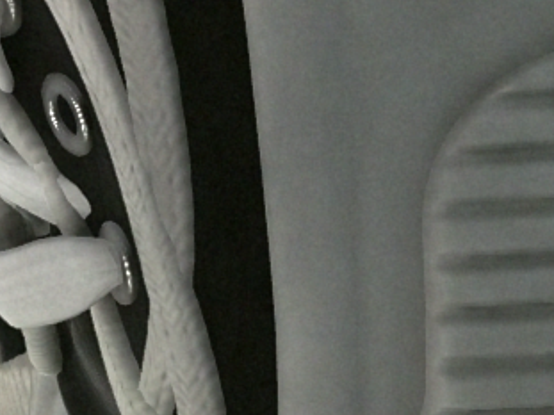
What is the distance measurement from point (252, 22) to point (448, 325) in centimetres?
3.2

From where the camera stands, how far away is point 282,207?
0.126 metres

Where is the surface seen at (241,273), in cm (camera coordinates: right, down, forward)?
(-0.3, 0.6, 13.1)

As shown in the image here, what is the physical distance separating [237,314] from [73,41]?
3.1 cm

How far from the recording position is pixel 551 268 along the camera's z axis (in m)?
0.125

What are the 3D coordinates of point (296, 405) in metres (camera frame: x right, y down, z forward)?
(0.002, 0.018, 0.128)

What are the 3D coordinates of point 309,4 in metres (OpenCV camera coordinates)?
(0.003, -0.018, 0.122)

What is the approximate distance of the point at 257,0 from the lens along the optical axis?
123 mm

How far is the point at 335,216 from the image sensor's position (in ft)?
0.410

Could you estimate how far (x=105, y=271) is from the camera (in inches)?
5.81

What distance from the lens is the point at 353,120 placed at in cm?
12.4

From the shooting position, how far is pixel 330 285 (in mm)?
126

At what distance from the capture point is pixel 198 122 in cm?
12.9

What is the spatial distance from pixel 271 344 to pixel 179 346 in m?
0.011

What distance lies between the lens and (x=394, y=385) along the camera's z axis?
127 millimetres
